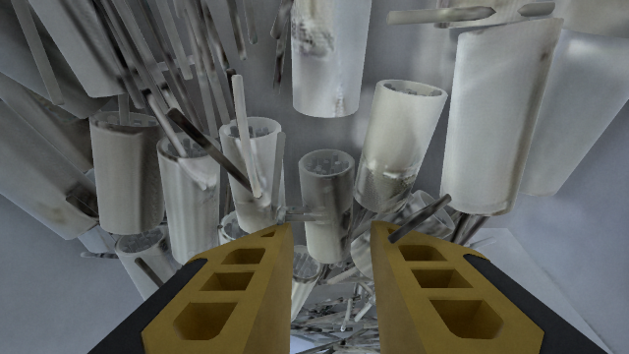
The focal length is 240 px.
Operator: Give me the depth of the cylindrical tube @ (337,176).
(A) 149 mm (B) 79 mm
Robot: (B)
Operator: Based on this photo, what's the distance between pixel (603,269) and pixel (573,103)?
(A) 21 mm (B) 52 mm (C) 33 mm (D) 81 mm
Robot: (B)
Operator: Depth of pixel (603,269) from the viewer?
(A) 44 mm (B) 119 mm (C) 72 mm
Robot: (C)
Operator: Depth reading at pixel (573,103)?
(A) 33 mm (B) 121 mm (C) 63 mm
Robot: (C)
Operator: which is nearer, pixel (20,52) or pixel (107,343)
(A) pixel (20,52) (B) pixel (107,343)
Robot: (B)
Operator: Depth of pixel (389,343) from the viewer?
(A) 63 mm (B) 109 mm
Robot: (A)
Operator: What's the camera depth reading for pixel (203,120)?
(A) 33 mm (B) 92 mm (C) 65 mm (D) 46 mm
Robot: (B)
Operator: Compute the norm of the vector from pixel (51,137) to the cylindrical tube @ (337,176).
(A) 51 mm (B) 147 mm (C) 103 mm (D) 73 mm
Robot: (C)
